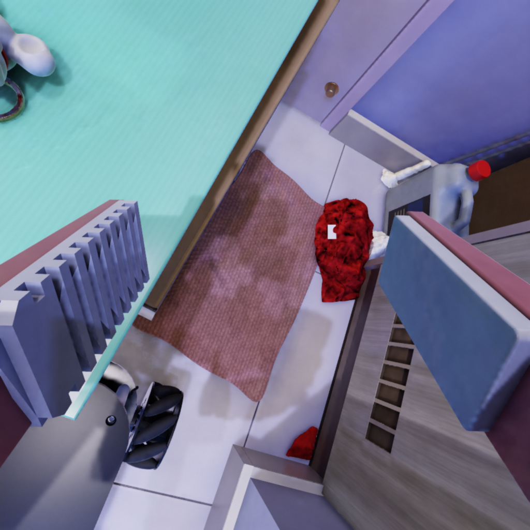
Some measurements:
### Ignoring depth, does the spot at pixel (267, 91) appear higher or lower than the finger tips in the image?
higher

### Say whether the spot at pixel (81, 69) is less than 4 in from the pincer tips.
no

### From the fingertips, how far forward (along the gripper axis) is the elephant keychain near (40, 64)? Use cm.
10.3

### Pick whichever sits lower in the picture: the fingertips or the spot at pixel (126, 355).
the spot at pixel (126, 355)

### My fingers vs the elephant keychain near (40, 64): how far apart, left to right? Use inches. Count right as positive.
-4.1

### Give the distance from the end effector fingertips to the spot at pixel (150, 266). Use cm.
10.1

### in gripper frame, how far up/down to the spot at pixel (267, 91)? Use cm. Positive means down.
-3.2

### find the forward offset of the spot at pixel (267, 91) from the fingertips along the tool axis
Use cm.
23.0

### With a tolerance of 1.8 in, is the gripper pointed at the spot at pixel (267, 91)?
yes

